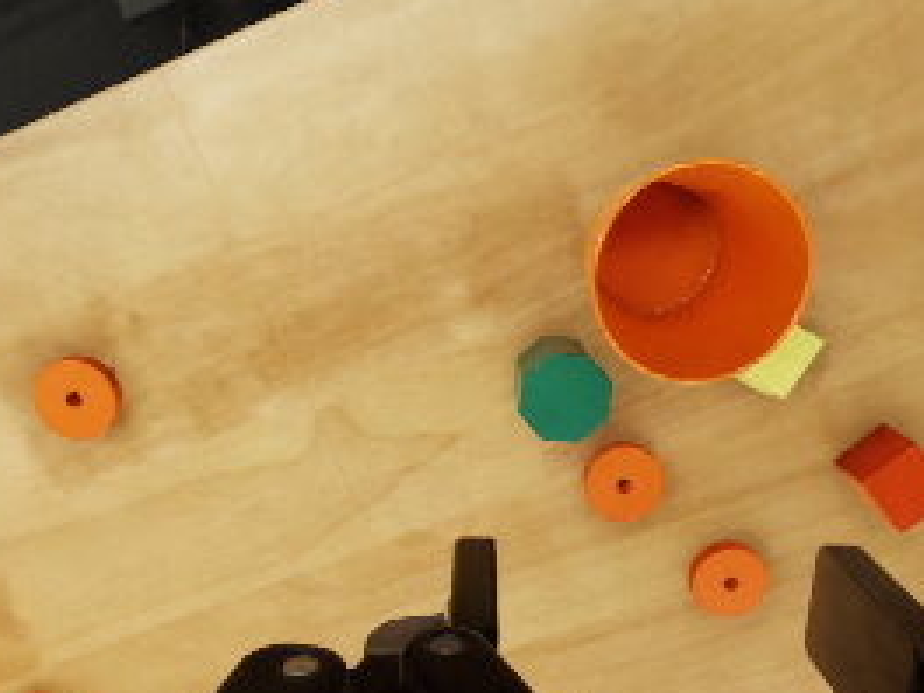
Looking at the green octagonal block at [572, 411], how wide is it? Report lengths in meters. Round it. 0.04
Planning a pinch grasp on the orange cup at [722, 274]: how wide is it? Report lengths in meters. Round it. 0.08
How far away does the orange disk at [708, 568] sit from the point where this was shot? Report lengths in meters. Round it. 0.44
